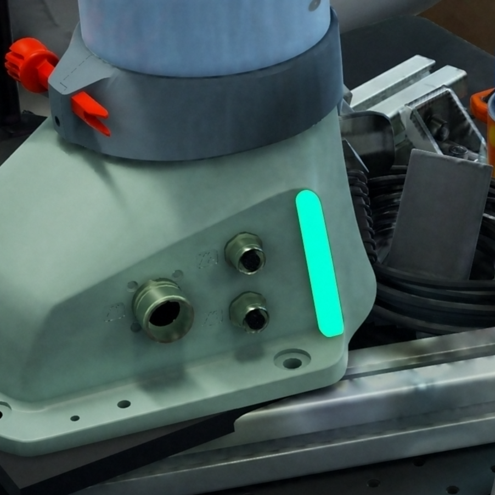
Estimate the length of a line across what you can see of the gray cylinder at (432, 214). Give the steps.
Real span ~ 4.2 cm
Endpoints: (399, 207), (480, 225)
Span in pixels = sqrt((480 - 399)**2 + (225 - 207)**2) = 83 px
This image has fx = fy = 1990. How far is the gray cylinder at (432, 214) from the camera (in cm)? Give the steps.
Distance from the camera = focal length * real span / span in pixels = 1990 * 4.2 / 83 = 100.7 cm
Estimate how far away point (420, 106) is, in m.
1.13
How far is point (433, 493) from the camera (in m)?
0.89
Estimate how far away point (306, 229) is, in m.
0.87
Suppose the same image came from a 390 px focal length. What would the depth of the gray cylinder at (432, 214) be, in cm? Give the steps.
Distance from the camera = focal length * real span / span in pixels = 390 * 4.2 / 83 = 19.7 cm
